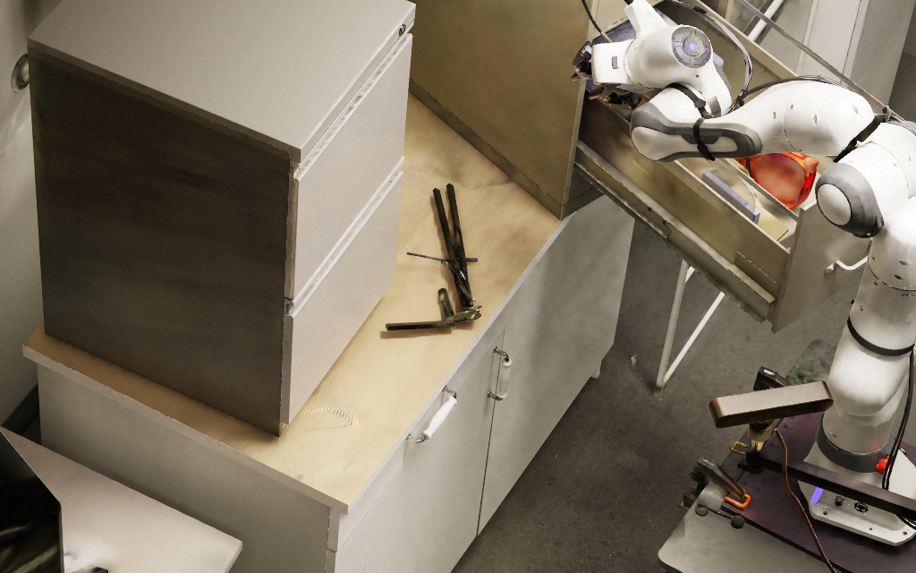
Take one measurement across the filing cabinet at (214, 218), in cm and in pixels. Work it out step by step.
Real size ~ 60.1 cm
Edges: (37, 218), (399, 218)
Size in pixels = 399 - 37 = 362 px
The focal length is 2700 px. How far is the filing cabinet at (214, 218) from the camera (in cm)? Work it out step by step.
Depth = focal length * real size / size in pixels = 2700 * 60.1 / 362 = 448.3 cm
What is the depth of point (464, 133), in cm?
498.7
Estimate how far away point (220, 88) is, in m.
4.06
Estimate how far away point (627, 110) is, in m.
4.70
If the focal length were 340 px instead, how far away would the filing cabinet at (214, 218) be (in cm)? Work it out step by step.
Depth = focal length * real size / size in pixels = 340 * 60.1 / 362 = 56.4 cm
